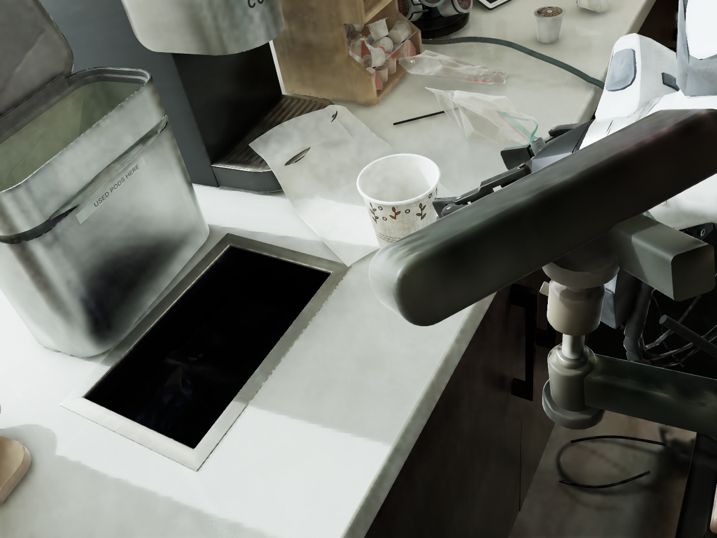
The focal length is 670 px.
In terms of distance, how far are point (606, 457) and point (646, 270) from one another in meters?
1.369

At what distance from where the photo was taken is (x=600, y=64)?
1.039 meters

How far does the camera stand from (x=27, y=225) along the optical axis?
2.019 ft

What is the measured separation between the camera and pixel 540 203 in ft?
0.896

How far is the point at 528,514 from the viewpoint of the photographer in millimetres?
1427

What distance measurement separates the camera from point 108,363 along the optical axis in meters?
0.721

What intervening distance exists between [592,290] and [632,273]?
0.090 feet

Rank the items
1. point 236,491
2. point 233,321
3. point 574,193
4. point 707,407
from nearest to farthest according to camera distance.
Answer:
1. point 574,193
2. point 707,407
3. point 236,491
4. point 233,321

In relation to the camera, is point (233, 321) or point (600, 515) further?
point (600, 515)

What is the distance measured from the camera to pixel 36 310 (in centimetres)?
69.6

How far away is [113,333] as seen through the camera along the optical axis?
733 millimetres

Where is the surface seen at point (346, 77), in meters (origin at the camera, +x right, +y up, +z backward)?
(-0.019, 0.297, -1.039)

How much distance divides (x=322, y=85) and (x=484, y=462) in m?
0.629

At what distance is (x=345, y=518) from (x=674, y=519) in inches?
43.16

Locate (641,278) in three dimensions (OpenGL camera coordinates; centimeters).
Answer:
(11.6, -0.4, -27.6)

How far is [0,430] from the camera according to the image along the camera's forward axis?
26.67 inches

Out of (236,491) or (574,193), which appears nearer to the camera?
(574,193)
